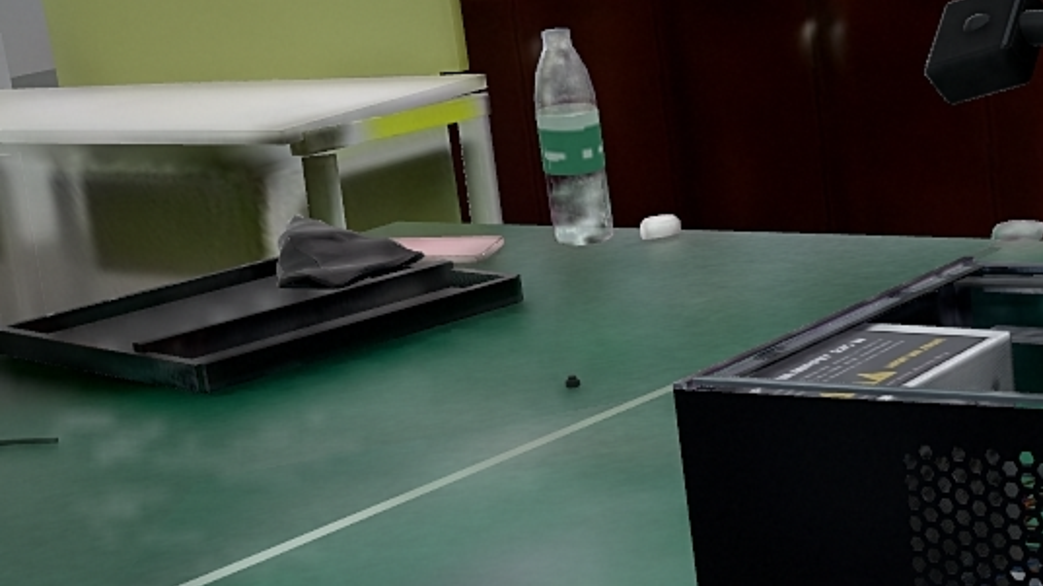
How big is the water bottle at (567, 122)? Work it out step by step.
Physical span ≈ 21.6 cm
Endpoints: (555, 29), (585, 244)
Span in the image = √((585 - 555)² + (244 - 29)²) = 217 px
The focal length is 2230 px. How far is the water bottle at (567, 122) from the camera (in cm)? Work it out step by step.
Distance from the camera = focal length × physical span / span in the image = 2230 × 21.6 / 217 = 222.0 cm
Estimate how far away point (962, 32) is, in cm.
91.5
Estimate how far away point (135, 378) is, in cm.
189.9
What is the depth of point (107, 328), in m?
2.091
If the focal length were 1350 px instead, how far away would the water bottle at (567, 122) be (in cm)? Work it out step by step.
Distance from the camera = focal length × physical span / span in the image = 1350 × 21.6 / 217 = 134.4 cm
